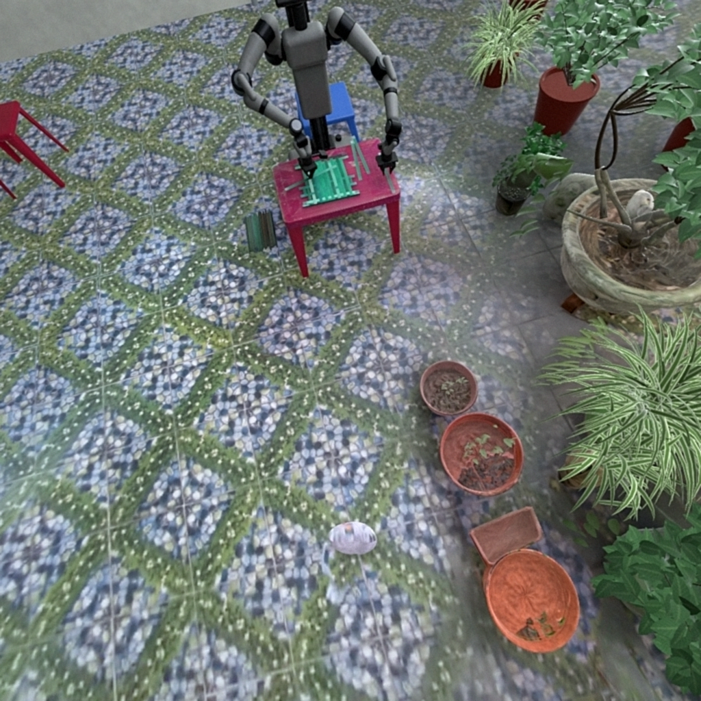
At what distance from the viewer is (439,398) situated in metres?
1.932

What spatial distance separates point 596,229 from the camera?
73.58 inches

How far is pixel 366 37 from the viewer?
169.7 centimetres

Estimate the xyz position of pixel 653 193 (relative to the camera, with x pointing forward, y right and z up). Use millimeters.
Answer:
(1889, 1492, 774)

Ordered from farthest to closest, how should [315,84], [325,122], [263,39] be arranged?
[325,122], [315,84], [263,39]

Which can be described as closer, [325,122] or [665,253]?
[665,253]

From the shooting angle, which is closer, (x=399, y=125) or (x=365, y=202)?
(x=399, y=125)

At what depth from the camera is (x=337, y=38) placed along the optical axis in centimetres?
176.4

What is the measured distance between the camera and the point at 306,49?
1.761m

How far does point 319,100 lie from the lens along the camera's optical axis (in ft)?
6.617

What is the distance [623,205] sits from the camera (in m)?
1.907

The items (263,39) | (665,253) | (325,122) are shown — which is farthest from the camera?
(325,122)

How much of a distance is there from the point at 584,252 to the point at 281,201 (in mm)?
1510

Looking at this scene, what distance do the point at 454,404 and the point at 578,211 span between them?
112.0cm

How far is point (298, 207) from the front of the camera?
199.2 centimetres

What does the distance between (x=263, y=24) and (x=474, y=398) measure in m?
1.896

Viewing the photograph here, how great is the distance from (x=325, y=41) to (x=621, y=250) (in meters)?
1.685

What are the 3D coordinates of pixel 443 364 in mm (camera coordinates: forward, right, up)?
(1952, 472, -71)

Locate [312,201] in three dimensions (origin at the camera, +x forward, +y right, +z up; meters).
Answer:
(1.990, -0.197, 0.772)

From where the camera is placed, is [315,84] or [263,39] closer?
[263,39]

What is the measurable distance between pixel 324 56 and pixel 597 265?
1620mm

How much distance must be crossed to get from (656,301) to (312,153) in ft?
6.649

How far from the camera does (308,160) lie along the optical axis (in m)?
1.870
